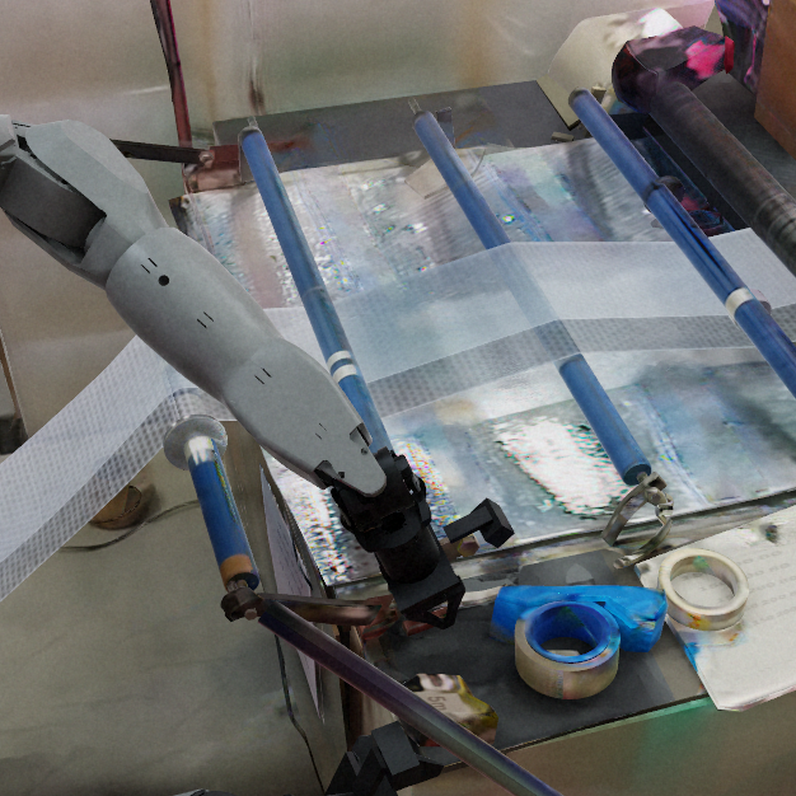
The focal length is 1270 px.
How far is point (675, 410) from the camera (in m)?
1.62
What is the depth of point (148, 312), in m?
1.18
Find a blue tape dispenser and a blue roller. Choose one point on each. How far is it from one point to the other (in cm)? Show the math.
Blue tape dispenser: pixel (637, 623), depth ~ 132.7 cm
Blue roller: pixel (190, 453), depth ~ 141.8 cm
Offset in the image plane ~ 52.0 cm
Depth offset = 141.8 - 132.7 = 9.1 cm
Distance = sqrt(offset in the image plane**2 + depth offset**2) = sqrt(52.0**2 + 9.1**2) = 52.8 cm
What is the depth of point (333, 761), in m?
1.71
